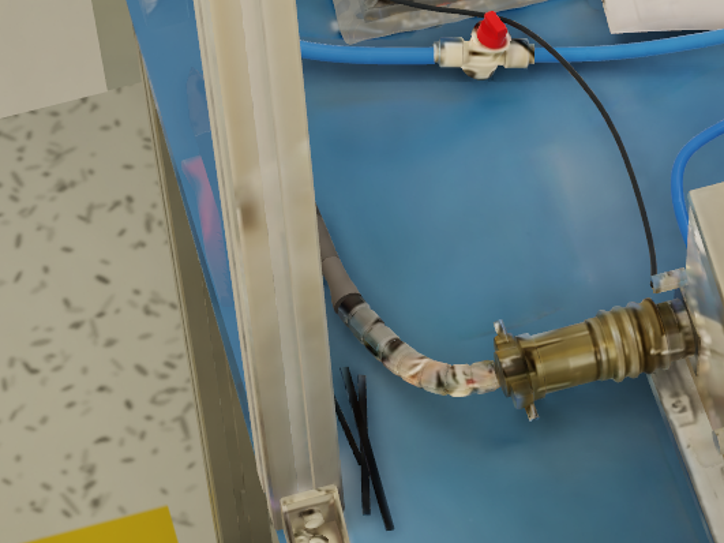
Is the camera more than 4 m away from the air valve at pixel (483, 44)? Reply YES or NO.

NO

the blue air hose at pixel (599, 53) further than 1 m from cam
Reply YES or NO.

YES

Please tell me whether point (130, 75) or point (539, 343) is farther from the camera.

point (130, 75)

